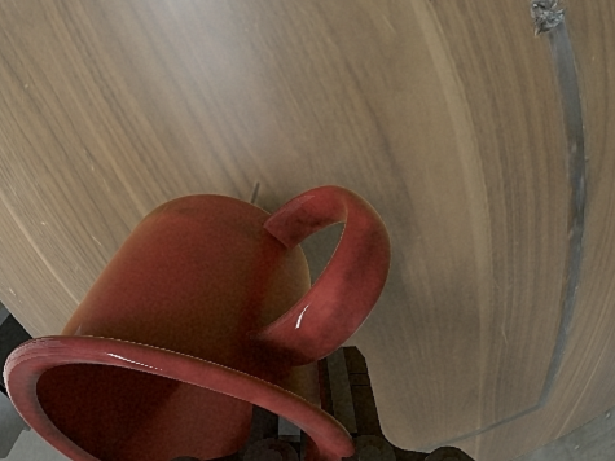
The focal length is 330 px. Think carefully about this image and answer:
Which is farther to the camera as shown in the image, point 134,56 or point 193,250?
point 134,56

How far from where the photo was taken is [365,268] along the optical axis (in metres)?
0.060

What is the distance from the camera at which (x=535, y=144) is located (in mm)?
154

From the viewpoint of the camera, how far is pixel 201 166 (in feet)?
0.526

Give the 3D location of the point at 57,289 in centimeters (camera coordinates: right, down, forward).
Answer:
(-19.4, 4.5, 20.2)

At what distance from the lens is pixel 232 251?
0.279ft

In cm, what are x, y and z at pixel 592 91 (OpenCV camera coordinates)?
(17.4, -8.5, 13.5)

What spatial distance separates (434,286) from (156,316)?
0.601 ft

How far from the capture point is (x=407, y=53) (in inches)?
5.29

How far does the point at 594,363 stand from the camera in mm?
274

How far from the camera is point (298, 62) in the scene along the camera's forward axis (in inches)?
5.39

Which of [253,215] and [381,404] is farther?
[381,404]

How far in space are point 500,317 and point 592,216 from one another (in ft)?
0.345

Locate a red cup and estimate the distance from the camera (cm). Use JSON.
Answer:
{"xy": [200, 339], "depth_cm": 5.7}

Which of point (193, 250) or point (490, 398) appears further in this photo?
point (490, 398)

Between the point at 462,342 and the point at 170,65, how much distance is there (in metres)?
0.269

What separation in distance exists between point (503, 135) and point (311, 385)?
0.159 meters

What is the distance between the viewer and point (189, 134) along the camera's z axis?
0.152 m
